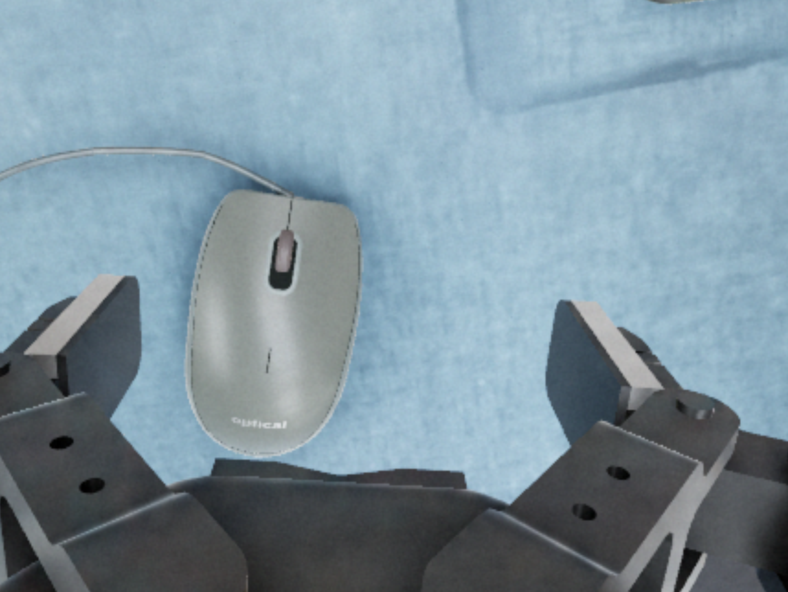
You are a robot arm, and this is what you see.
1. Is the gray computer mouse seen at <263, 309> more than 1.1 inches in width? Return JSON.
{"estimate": true}
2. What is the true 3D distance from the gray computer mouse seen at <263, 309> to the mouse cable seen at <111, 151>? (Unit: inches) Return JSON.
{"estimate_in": 2.9}
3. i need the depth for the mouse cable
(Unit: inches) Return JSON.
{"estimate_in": 9.4}
